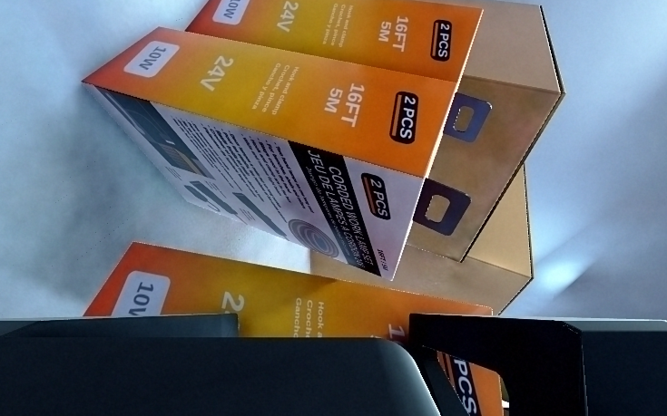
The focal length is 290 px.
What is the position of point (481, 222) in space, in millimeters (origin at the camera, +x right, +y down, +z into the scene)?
(162, 16, 312)

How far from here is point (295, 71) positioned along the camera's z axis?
5.14 inches

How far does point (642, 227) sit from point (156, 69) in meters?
0.97

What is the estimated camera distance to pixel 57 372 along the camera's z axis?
0.03 metres

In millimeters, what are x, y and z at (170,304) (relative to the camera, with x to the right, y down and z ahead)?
(-68, 40, 120)

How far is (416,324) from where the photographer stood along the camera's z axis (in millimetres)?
100

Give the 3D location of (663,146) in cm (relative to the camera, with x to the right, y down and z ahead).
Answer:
(63.8, -11.9, 54.9)

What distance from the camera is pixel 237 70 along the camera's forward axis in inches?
5.28

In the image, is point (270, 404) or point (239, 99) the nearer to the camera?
point (270, 404)

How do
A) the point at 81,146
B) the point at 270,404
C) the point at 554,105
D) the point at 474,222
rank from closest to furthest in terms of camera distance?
the point at 270,404
the point at 81,146
the point at 554,105
the point at 474,222

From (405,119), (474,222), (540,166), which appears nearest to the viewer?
(405,119)

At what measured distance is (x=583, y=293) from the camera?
877 millimetres

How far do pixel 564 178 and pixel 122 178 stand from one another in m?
0.83

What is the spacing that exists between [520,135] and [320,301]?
22.3cm

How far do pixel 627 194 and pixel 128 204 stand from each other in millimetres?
905

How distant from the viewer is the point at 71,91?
13.7cm

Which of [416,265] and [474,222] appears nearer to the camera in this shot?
[474,222]

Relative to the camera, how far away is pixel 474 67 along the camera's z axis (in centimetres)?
23.9

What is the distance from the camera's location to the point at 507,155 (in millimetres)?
254

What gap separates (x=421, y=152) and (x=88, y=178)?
171 mm

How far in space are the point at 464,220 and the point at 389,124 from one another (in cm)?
25.1

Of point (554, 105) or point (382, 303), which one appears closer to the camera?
point (382, 303)

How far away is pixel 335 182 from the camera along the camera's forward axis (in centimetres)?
11.6
